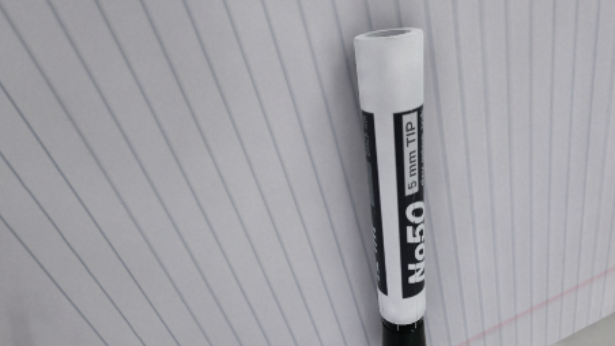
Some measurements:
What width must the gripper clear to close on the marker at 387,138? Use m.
0.016 m
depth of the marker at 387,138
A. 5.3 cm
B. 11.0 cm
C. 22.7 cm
B. 11.0 cm
